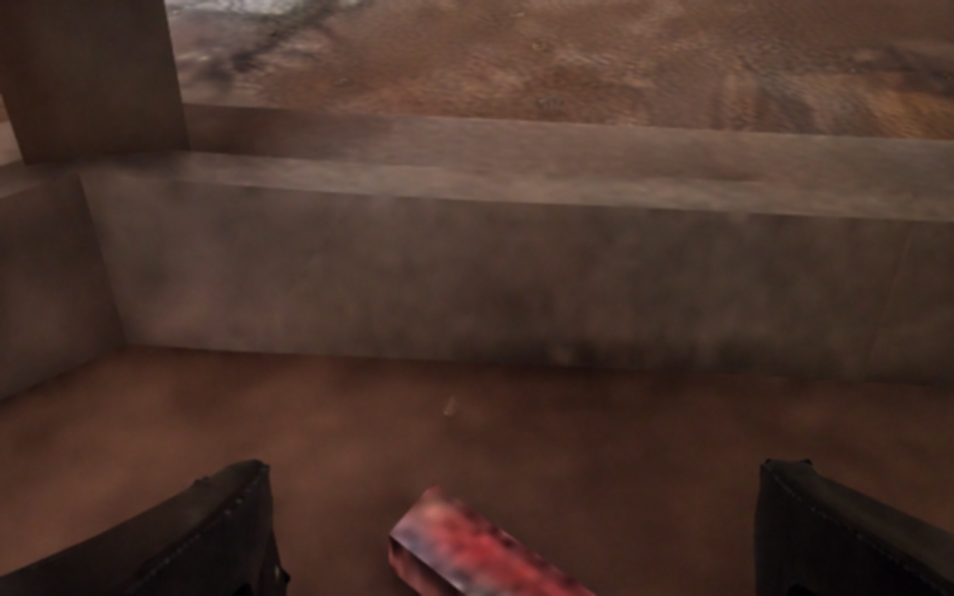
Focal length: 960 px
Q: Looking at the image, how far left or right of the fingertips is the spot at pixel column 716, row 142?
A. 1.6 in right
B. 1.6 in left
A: A.
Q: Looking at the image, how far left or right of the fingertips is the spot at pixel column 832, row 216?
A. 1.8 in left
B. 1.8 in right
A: B.
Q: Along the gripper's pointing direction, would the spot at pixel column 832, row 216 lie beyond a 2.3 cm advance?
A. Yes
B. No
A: A.
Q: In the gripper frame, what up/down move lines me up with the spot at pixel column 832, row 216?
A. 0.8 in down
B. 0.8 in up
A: B.
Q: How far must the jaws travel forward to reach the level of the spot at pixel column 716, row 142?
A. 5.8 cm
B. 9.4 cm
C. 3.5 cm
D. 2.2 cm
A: B.
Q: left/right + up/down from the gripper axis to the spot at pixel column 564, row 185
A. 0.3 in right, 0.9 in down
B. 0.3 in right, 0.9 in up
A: B.
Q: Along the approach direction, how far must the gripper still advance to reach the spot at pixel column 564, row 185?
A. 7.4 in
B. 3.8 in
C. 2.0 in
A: C.
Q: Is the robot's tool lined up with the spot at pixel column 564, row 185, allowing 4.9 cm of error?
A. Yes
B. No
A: A.
